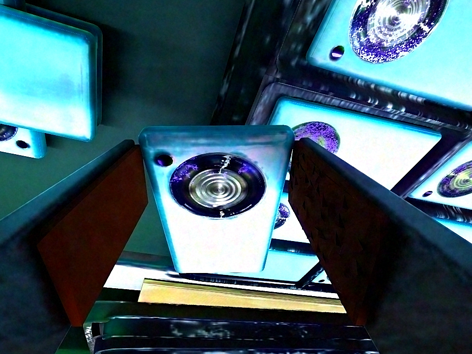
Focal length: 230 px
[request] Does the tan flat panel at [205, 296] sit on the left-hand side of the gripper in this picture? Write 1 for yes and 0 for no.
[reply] 1
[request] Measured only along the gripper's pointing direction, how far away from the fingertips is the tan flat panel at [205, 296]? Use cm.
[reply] 10.5
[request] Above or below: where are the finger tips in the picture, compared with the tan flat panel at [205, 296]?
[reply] above
